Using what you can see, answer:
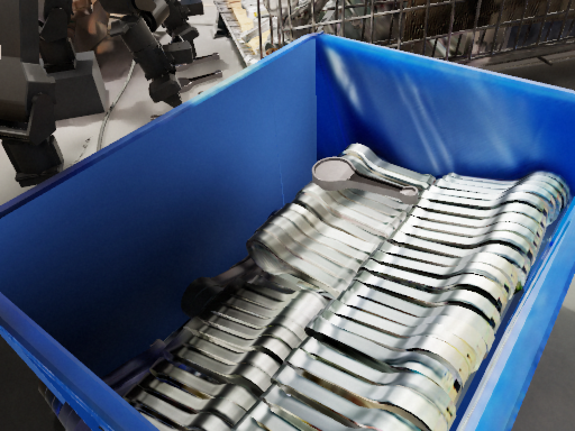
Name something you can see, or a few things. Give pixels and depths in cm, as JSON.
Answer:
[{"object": "grey wire mesh cage", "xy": [291, 30], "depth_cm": 72.4}, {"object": "stacked metal rods", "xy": [328, 258], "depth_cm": 55.7}]

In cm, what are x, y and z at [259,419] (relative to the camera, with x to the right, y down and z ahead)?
(-2.3, 16.8, 39.4)

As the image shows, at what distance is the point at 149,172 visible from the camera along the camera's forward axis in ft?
1.67

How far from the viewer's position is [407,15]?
81.5 centimetres

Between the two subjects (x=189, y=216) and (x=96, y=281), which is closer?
(x=96, y=281)

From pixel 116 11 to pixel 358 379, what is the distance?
32.16 inches

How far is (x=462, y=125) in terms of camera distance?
0.60 meters

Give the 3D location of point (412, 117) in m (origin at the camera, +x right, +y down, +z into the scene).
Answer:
(0.167, -0.131, 0.638)

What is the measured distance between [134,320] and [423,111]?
0.45 metres

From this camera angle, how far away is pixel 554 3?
883 millimetres

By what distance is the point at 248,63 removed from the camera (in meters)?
0.94

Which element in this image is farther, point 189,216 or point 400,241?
point 189,216

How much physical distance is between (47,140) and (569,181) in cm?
72.5

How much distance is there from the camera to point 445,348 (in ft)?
1.28

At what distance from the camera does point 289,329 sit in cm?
50.1

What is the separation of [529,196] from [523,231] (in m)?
0.06

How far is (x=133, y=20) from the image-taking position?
919mm

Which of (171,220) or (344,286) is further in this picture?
(171,220)
